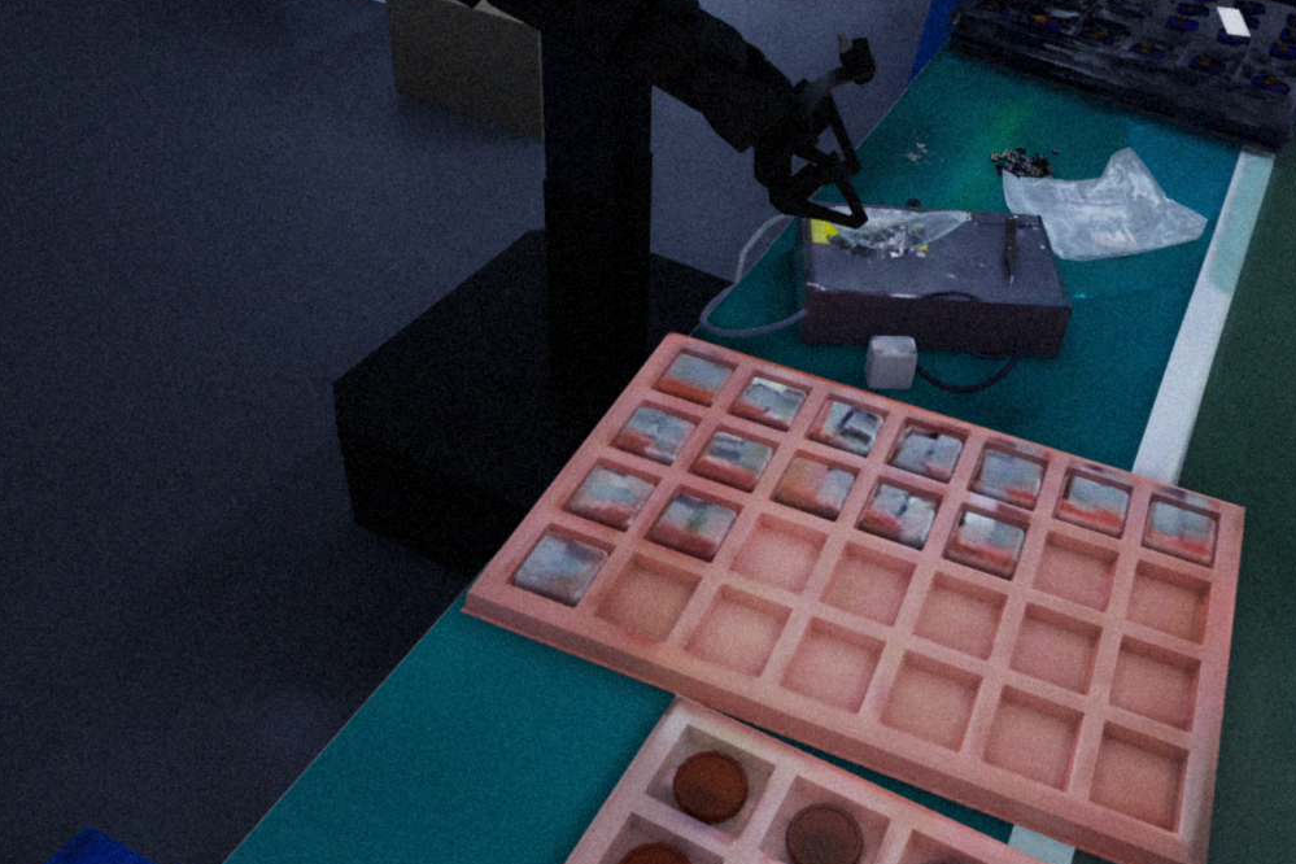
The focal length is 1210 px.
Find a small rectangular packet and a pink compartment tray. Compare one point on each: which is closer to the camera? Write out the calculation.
Small rectangular packet: at (1078, 496), depth ≈ 93.8 cm
Pink compartment tray: at (873, 660), depth ≈ 81.7 cm
Compare the depths: 81.7 < 93.8
Closer to the camera: pink compartment tray
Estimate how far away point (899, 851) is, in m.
0.698
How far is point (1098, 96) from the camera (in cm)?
152.8
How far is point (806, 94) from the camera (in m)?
1.043
